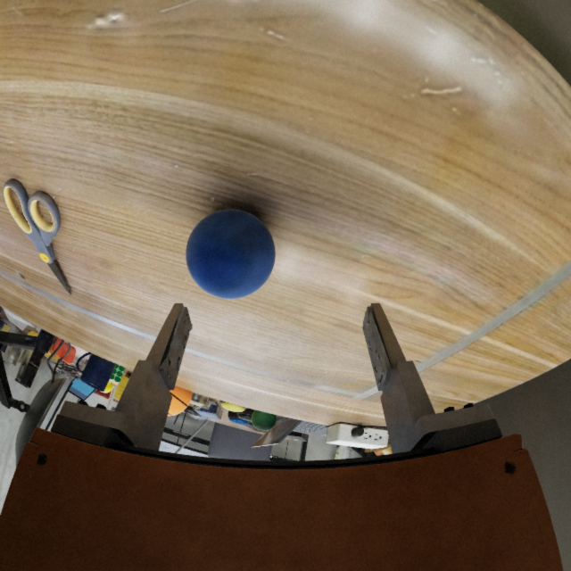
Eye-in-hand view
Question: Estimate depth: point [449, 129]. (in meters)
Answer: about 0.123 metres

Question: Estimate depth: the white power strip seen at [343, 433]. (in meters)
Answer: about 0.605 metres

Question: Estimate depth: the grey scissors seen at [40, 237]. (in meters)
Answer: about 0.239 metres

Question: Estimate depth: the blue ball seen at [216, 244]. (in meters)
Answer: about 0.158 metres

Question: Estimate depth: point [370, 392]. (in meters)
Answer: about 0.432 metres

Question: Estimate depth: point [98, 270]. (in meters)
Answer: about 0.288 metres

Question: What depth does the camera see point [192, 251] at, in meters?
Answer: about 0.165 metres

